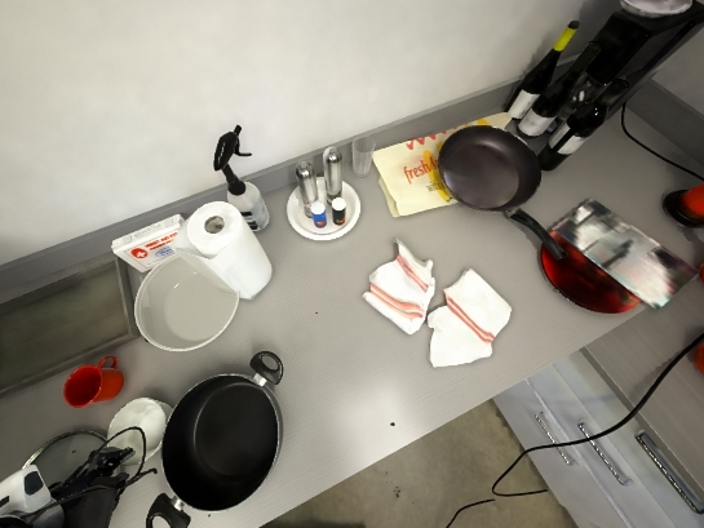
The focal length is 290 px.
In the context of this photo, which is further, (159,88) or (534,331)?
(534,331)

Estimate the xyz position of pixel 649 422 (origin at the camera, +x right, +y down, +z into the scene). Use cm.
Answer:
(68.4, 36.8, 73.4)

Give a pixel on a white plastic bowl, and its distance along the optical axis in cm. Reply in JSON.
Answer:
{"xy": [165, 313], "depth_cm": 75.8}

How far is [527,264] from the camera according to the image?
0.865 m

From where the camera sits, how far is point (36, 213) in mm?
630

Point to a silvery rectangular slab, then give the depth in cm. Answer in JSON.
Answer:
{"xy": [597, 236], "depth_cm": 88.0}

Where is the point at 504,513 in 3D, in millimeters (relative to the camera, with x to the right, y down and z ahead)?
(700, 1163, 1427)

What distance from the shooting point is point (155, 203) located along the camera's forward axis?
76.9 cm

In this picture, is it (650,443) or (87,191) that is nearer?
(87,191)

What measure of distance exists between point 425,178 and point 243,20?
25.35 inches

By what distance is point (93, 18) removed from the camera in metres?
0.407

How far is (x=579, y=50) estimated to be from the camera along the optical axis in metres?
1.060

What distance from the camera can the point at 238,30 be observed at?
20.23 inches

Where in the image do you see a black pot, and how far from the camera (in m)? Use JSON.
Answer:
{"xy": [206, 424], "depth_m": 0.670}

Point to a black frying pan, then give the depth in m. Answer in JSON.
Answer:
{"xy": [477, 173], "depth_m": 0.963}

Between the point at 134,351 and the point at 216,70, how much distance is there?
718mm

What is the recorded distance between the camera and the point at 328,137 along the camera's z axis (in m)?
0.861

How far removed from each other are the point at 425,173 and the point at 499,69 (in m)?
0.404

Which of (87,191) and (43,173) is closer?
(43,173)

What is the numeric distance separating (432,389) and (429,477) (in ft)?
3.439

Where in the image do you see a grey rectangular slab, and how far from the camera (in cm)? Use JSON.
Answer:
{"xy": [72, 307], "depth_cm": 74.5}

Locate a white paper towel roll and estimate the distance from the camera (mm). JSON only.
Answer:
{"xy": [216, 248], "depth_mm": 540}

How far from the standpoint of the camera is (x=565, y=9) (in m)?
0.858
